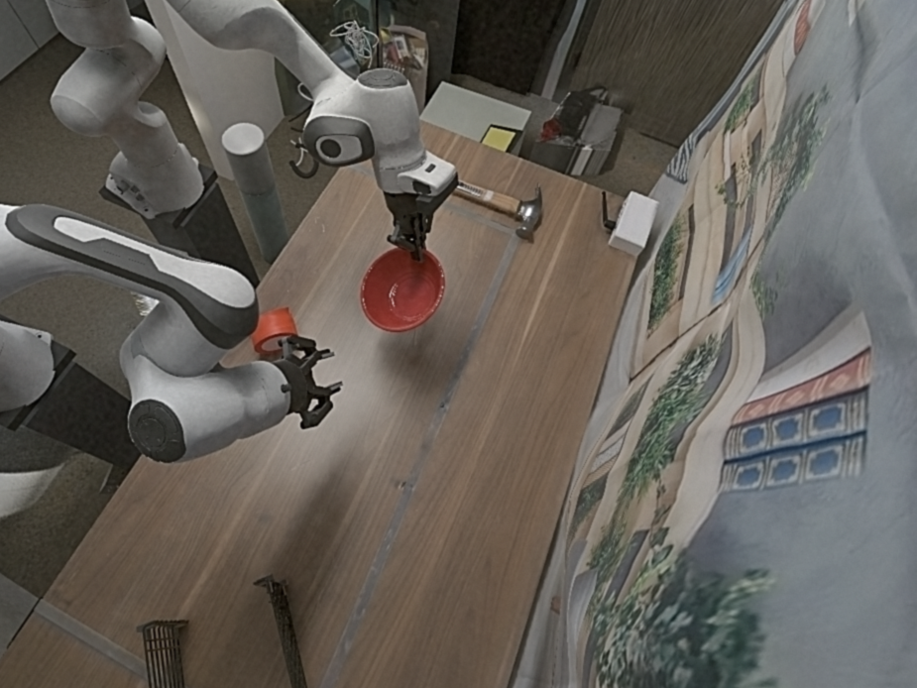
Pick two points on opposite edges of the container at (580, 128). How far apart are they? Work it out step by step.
Actual size ≈ 28.3 cm
Endpoints: (551, 117), (613, 141)
Size in pixels = √((613 - 551)² + (141 - 117)²) = 66 px
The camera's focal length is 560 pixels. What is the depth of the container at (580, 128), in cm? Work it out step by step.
Depth = focal length × actual size / size in pixels = 560 × 28.3 / 66 = 240.1 cm
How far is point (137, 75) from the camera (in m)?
1.004
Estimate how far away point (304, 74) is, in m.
0.892
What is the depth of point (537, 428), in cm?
108.4
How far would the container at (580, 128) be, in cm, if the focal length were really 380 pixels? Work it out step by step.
Depth = focal length × actual size / size in pixels = 380 × 28.3 / 66 = 162.9 cm
